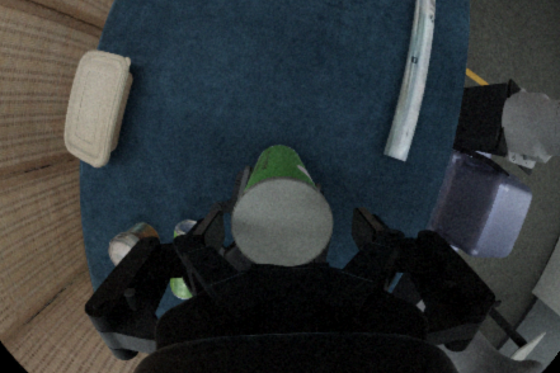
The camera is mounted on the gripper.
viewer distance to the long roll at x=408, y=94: 11.9 in
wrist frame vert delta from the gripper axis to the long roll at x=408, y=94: 4.4 in up
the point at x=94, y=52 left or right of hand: left
